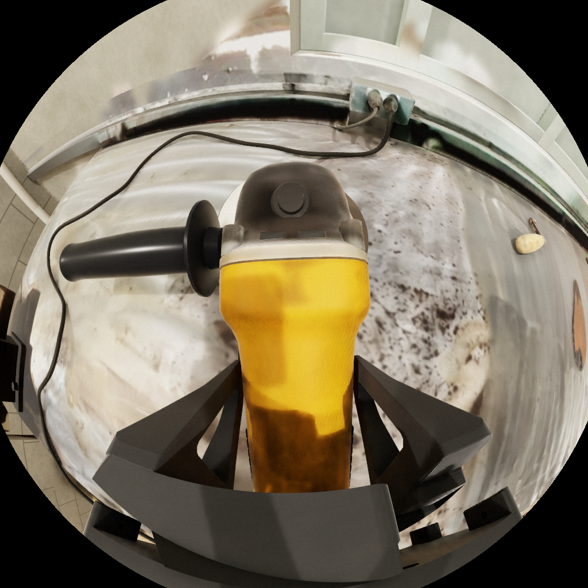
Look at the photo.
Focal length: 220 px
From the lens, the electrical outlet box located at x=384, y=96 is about 21.6 cm away.
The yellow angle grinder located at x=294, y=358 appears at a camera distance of 8.2 cm.
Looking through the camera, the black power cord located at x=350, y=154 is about 27.5 cm away.
